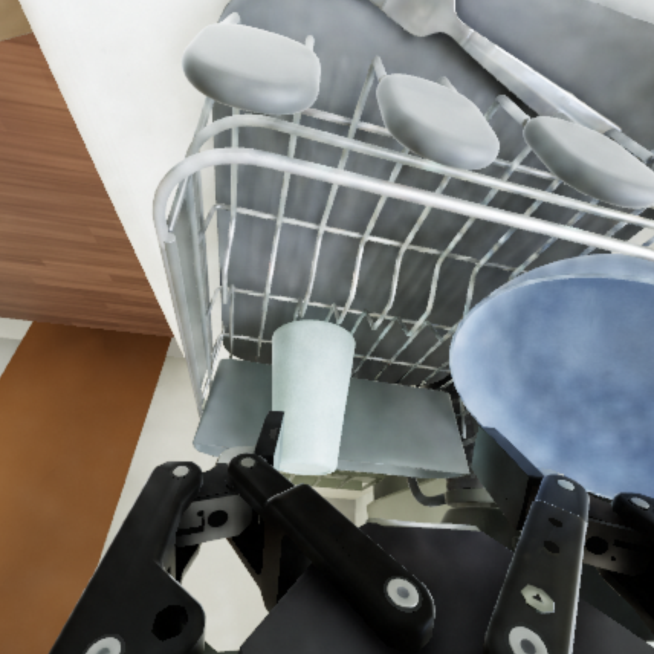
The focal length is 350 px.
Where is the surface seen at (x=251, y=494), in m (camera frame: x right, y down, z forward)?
(-0.021, 0.046, 0.093)

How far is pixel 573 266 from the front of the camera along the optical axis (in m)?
0.183

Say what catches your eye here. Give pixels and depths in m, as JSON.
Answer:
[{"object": "dish rack", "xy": [413, 193], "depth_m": 0.136}]

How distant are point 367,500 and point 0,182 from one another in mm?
2120

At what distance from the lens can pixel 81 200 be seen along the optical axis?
55.91 inches

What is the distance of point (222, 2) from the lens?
7.20 inches

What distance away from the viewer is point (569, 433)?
27.4 cm

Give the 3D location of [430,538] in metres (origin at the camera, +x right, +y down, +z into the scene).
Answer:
(0.025, 0.053, 0.087)

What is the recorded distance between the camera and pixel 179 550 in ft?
0.323

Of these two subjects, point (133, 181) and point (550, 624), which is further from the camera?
point (133, 181)

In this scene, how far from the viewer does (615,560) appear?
0.102 meters

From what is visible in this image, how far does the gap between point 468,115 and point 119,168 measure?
259 millimetres

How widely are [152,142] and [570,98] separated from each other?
10.24 inches

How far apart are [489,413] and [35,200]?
1.863m

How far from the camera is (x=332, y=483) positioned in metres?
1.335

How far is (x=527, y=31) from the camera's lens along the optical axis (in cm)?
17.1

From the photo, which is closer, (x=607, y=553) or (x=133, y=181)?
(x=607, y=553)

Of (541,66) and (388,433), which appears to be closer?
(541,66)
